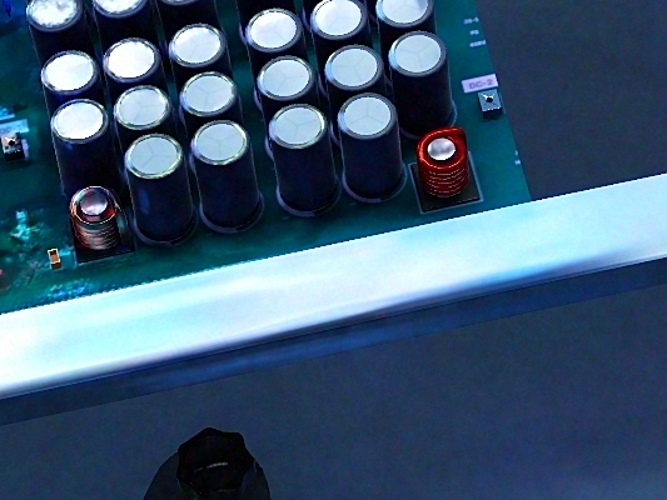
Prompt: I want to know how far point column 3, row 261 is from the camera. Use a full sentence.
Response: The estimated depth of point column 3, row 261 from the camera is 1.83 m.

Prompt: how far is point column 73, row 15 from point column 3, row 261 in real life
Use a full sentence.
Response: Taking depth into account, point column 3, row 261 and point column 73, row 15 are 0.16 m apart.

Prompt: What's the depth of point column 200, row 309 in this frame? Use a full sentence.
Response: From the viewpoint of this photo, point column 200, row 309 is 1.80 m away.

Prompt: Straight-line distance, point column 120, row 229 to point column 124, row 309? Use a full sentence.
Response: distance from point column 120, row 229 to point column 124, row 309 is roughly 0.05 m

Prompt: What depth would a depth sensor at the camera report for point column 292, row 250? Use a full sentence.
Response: The z-distance from the camera to point column 292, row 250 is 1.82 m.

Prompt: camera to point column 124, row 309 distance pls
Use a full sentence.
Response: Measured from the camera, point column 124, row 309 is 1.80 m away.

